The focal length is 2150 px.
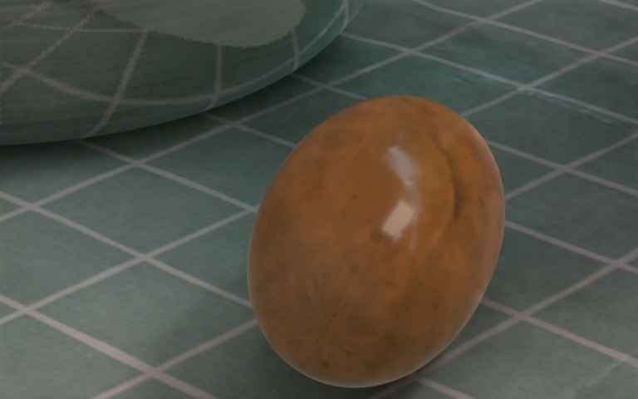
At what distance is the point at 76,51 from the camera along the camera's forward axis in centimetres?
59.0

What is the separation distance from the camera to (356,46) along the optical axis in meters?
0.700

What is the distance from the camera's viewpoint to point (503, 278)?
0.546 m

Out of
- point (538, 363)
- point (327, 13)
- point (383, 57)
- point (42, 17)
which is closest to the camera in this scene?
point (538, 363)

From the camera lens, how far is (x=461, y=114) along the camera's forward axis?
645mm

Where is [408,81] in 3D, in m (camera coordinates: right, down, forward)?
(0.028, -0.037, 0.670)

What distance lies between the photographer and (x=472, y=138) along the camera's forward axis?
0.506m

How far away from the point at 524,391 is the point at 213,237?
0.114 metres

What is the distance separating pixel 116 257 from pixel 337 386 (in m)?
0.091

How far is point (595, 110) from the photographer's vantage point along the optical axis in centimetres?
64.5

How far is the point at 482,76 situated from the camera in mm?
672

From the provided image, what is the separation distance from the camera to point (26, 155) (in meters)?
0.627

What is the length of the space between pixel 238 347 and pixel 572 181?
5.05 inches

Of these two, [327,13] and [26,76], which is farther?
[327,13]

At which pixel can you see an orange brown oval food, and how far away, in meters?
[367, 218], 0.465 meters

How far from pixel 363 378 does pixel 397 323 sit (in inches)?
0.67

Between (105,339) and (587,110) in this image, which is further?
(587,110)

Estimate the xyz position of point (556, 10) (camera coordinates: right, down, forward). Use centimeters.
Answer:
(8.0, -6.4, 72.6)
